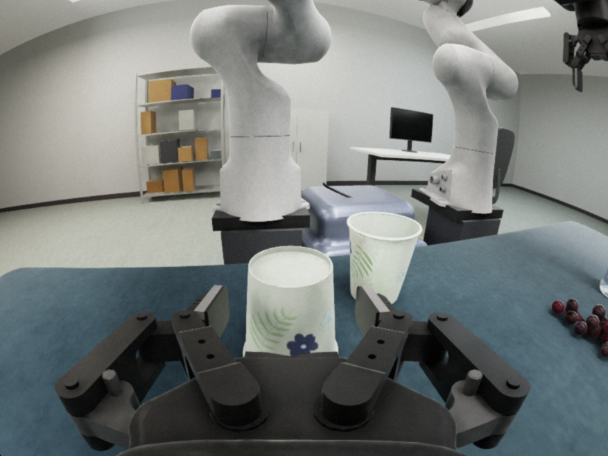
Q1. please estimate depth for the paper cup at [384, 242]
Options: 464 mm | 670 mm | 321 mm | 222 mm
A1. 222 mm

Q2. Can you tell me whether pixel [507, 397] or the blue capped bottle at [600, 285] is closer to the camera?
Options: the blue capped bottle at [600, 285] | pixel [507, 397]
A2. pixel [507, 397]

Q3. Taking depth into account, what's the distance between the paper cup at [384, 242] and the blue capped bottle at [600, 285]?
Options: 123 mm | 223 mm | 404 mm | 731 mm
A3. 404 mm

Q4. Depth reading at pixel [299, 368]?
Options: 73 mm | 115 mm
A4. 73 mm

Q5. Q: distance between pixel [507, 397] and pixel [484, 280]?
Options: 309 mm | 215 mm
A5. 309 mm

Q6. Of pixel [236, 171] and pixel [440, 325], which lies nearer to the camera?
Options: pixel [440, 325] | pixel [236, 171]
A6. pixel [440, 325]

